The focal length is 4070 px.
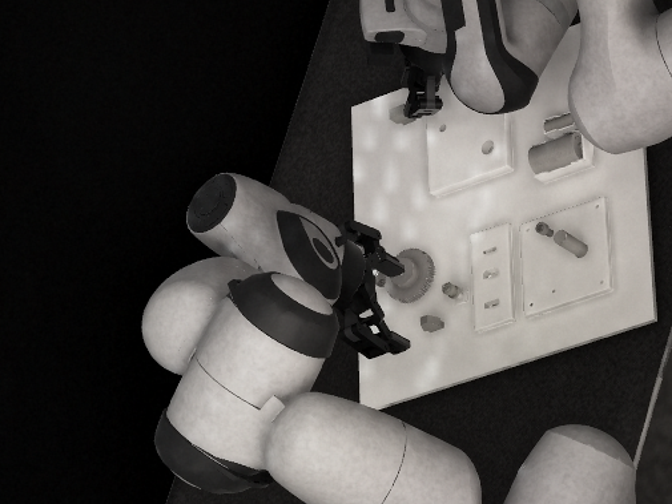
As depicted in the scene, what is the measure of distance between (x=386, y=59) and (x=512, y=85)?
0.675 feet

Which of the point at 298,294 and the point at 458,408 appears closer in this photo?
the point at 298,294

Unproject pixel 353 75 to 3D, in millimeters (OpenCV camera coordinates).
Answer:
(20, -204, 4692)

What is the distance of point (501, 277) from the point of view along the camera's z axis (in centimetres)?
443.6

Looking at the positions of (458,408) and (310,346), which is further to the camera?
(458,408)

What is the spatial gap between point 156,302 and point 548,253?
693mm

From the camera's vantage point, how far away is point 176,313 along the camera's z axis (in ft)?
12.560

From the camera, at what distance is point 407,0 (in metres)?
4.363

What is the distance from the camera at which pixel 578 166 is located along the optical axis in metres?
4.422

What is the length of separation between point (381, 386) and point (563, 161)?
1.065ft

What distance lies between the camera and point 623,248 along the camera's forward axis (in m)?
4.358

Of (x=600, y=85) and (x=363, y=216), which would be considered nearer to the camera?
(x=600, y=85)

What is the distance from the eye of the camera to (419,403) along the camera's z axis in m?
4.463

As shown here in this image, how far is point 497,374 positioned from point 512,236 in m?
0.158

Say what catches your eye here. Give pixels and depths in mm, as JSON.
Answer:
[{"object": "large gray gear", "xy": [407, 283], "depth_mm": 4502}, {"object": "large gray cylinder", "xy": [544, 154], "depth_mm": 4426}]

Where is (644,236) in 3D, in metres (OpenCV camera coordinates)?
(0.329, -0.017, 4.347)

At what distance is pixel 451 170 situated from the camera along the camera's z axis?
452.5 centimetres

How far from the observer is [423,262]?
4508mm
